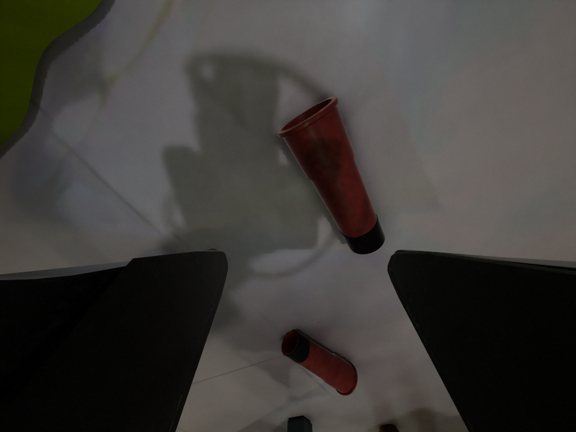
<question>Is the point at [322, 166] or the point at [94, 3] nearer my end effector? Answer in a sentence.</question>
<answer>From the fingertips, the nearer of the point at [322, 166] and the point at [94, 3] is the point at [322, 166].</answer>
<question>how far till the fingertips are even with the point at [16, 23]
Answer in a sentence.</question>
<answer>The gripper's remaining advance to be level with the point at [16, 23] is 3.7 in.</answer>
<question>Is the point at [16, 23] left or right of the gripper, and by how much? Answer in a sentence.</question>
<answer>The off-center distance of the point at [16, 23] from the gripper centerline is 6.3 in to the left.</answer>
